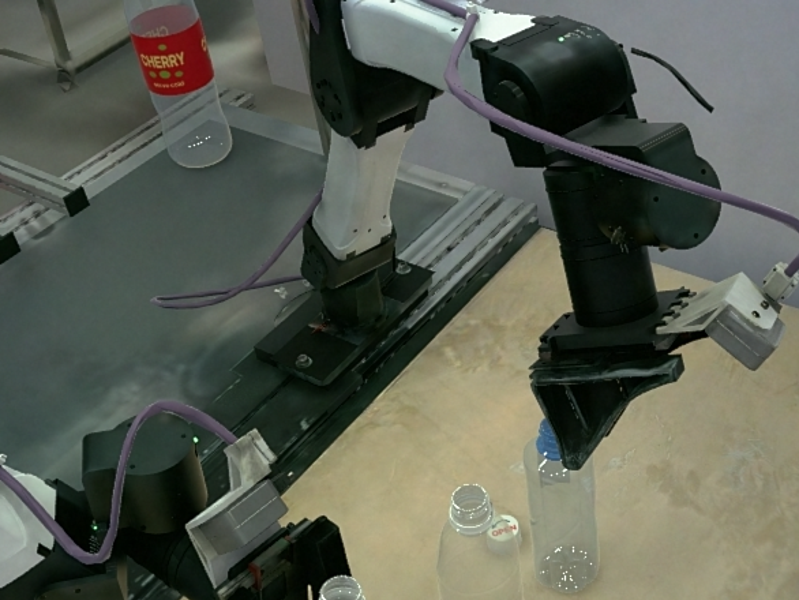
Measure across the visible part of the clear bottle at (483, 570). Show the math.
Actual size ≈ 6.1 cm
Edge pixels: (436, 576), (520, 566)
Apparent size = √((520 - 436)² + (576 - 566)²) = 85 px
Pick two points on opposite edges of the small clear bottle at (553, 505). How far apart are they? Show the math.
Actual size ≈ 5.4 cm
Edge pixels: (527, 508), (595, 501)
Apparent size = √((595 - 527)² + (508 - 501)²) = 68 px
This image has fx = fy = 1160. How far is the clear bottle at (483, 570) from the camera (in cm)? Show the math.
Distance = focal length · actual size / apparent size = 1160 · 6.1 / 85 = 83.2 cm
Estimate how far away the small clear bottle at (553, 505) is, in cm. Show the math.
Distance = focal length · actual size / apparent size = 1160 · 5.4 / 68 = 92.1 cm
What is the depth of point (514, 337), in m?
1.238
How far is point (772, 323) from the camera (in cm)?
71.9
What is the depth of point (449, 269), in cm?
133.5
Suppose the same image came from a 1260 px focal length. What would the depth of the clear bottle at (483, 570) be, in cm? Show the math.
Distance = focal length · actual size / apparent size = 1260 · 6.1 / 85 = 90.4 cm
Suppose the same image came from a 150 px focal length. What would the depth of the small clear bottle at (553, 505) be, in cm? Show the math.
Distance = focal length · actual size / apparent size = 150 · 5.4 / 68 = 11.9 cm
